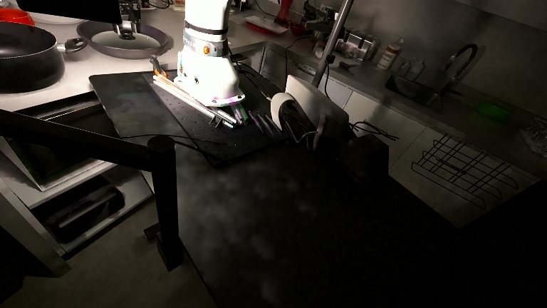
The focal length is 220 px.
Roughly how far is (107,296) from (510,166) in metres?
2.131

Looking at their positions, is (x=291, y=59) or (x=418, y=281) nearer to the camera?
(x=418, y=281)

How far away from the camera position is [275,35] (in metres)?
1.633

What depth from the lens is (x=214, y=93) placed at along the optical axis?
0.623 metres

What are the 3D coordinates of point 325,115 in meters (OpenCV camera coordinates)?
(0.142, -0.107, 0.615)

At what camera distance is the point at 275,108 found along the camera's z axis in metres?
0.672

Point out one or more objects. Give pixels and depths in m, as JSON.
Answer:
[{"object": "black pot", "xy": [23, 59], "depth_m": 0.564}, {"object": "frying pan", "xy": [85, 31], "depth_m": 0.884}, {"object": "toaster", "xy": [360, 50], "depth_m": 1.622}]

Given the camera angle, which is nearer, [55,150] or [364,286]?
[364,286]

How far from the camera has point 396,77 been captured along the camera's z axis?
1671 mm

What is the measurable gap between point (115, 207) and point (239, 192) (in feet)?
3.353

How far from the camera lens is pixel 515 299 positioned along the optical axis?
19.43 inches

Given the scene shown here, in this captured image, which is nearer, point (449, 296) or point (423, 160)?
point (449, 296)

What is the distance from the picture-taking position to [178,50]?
3.425 feet

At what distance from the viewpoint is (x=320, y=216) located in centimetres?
51.7

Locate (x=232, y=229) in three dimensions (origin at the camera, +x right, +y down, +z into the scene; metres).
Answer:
(-0.080, 0.149, 0.438)

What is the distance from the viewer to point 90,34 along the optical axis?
90.3 cm

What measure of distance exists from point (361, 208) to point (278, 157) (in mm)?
255

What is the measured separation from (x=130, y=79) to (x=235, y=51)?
2.305 ft
